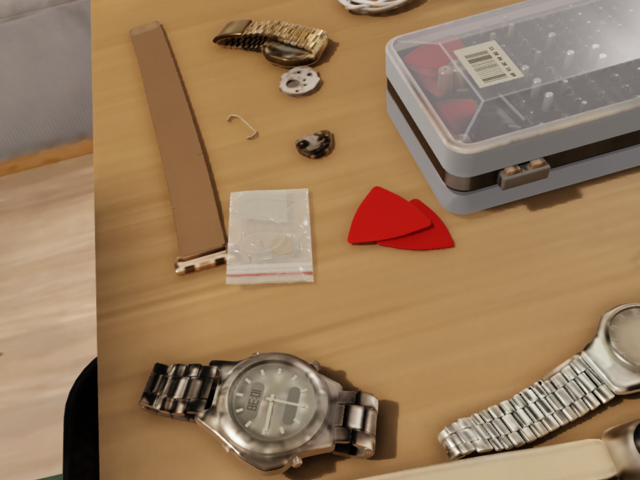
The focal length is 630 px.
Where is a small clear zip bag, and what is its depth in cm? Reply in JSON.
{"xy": [268, 222], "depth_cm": 30.7}
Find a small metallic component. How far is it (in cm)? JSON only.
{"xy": [303, 144], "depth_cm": 34.4}
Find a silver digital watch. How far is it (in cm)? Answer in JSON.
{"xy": [295, 412], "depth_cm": 22.7}
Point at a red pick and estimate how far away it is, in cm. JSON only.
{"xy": [391, 213], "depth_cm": 30.2}
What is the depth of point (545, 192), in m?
0.300
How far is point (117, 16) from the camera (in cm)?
47.1
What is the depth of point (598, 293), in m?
0.262
